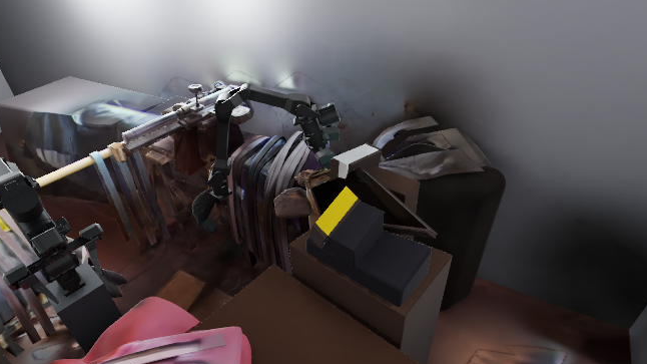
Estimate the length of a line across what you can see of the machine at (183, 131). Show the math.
Physical size ≈ 35.3 cm
Endpoints: (167, 108), (206, 164)
Apparent size = √((206 - 167)² + (164 - 108)²) = 68 px
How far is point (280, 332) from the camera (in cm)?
100.3
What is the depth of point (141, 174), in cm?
196.3
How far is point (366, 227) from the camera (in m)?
0.937
